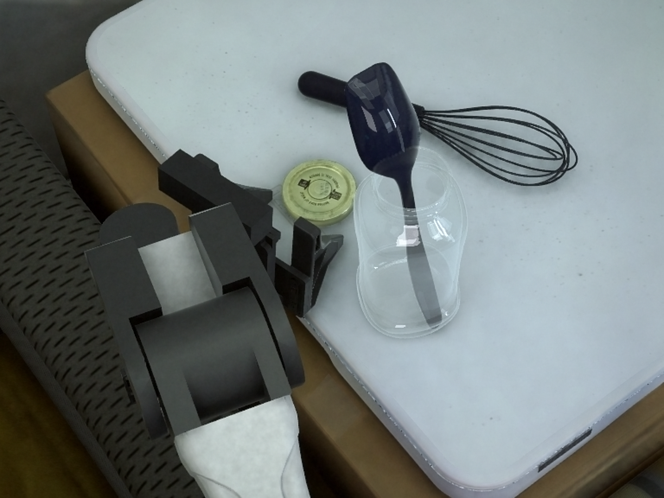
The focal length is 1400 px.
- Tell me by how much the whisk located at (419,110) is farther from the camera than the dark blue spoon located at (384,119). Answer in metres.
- Approx. 0.24 m
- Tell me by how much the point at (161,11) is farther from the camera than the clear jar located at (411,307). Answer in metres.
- Approx. 0.25 m
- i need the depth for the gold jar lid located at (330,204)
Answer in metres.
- Approx. 1.21 m
